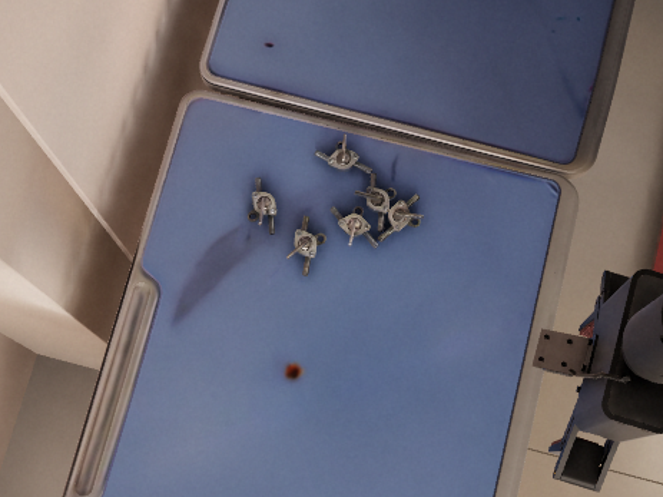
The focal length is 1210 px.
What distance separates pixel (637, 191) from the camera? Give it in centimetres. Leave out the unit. 191.8
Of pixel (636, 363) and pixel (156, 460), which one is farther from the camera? pixel (156, 460)
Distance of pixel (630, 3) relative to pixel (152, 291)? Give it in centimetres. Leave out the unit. 54.8
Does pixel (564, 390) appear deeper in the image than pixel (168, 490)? Yes.
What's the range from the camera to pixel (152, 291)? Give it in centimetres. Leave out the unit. 113.9
